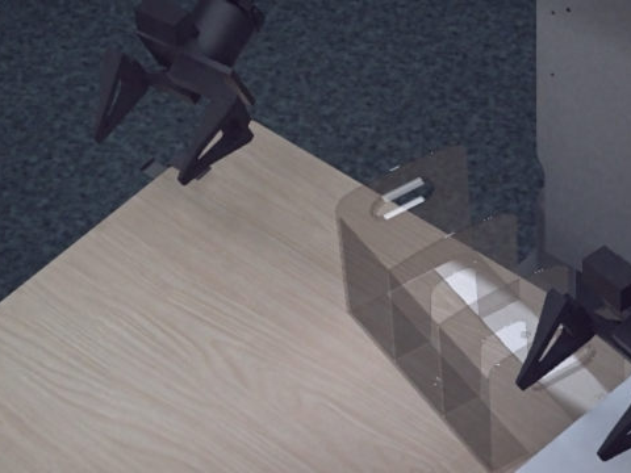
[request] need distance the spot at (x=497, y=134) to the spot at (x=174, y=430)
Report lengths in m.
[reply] 1.25 meters
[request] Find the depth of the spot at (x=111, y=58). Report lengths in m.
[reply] 2.06 meters
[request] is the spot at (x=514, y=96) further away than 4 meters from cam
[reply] no
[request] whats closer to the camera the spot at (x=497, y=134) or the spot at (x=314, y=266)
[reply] the spot at (x=314, y=266)
